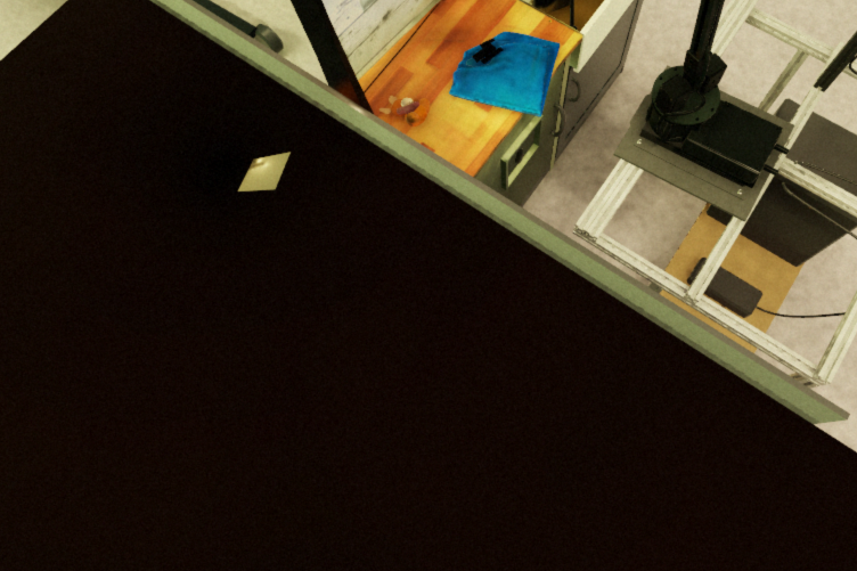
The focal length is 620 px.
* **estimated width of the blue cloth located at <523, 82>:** 15.5 cm
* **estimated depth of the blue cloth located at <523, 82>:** 104.5 cm
